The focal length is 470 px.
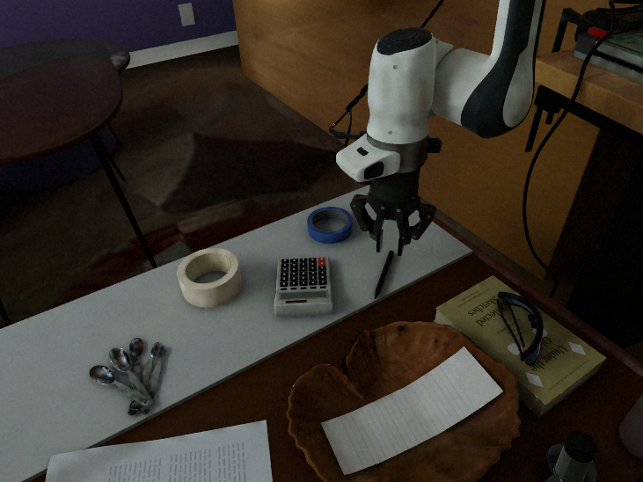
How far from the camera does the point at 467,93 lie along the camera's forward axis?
23.63 inches

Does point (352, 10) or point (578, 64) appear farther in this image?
point (352, 10)

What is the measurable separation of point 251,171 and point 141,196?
46.7cm

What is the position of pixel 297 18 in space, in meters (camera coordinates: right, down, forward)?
(-0.109, -1.016, 2.131)

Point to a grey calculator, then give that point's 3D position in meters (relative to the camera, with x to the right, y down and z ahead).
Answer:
(300, 292), at (-0.036, 0.088, 0.797)

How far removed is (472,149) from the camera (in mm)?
1508

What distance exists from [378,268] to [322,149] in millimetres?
1378

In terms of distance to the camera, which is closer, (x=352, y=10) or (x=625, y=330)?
(x=625, y=330)

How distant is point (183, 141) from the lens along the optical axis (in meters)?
2.272

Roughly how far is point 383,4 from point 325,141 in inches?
28.44

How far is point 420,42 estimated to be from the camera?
0.574 metres

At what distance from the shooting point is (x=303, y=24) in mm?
2102

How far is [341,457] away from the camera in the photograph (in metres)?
0.582

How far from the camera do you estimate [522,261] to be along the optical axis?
150.6 cm

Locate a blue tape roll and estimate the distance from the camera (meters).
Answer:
[312, 220], 0.952 meters

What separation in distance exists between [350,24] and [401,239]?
4.385 feet

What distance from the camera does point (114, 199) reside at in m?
1.900

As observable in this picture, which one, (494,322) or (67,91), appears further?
(67,91)

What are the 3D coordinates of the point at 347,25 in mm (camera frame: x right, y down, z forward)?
(103, -844, 1830)

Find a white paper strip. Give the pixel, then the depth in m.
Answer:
(435, 410), 0.637 m

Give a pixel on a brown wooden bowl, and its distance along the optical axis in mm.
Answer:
[384,352], 705 mm

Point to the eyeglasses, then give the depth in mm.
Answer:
[518,302], 737 mm
